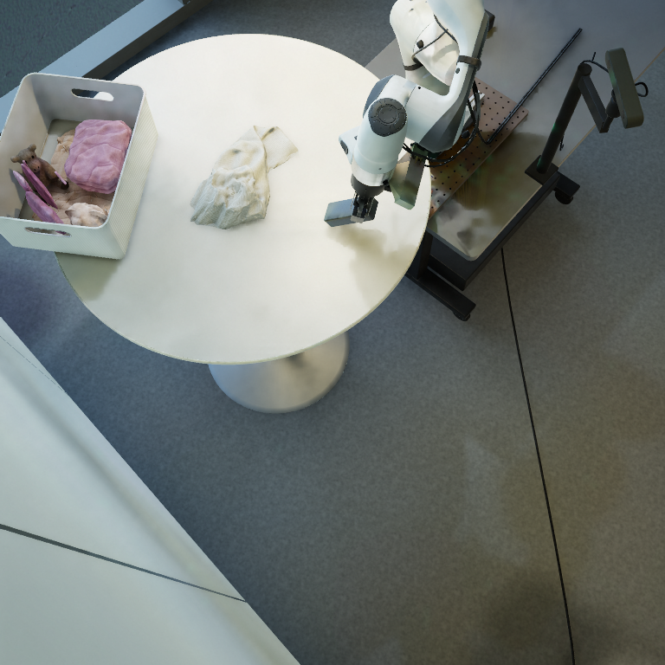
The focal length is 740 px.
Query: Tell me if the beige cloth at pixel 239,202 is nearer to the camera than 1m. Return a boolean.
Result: false
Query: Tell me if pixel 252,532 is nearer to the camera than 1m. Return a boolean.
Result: false
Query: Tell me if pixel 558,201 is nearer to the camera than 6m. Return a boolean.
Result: true
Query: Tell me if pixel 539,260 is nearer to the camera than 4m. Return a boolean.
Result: true
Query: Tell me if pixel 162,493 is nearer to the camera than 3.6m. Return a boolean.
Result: true
